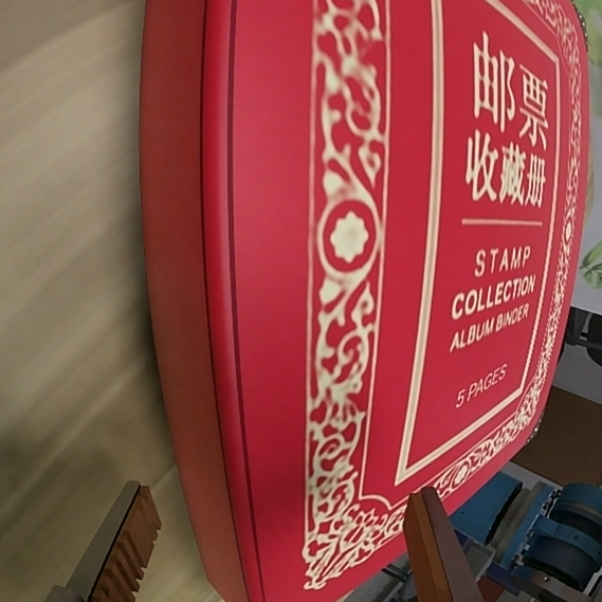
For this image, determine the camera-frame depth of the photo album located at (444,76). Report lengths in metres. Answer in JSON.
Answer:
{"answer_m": 0.099}
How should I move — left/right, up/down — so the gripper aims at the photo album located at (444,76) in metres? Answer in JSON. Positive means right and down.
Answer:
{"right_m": 0.050, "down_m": -0.116}
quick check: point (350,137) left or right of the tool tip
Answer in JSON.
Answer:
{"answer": "right"}
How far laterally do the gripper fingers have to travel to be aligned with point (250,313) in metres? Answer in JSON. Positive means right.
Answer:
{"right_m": -0.004}
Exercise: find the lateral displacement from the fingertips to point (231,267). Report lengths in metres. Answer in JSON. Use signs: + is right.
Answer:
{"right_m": -0.007}
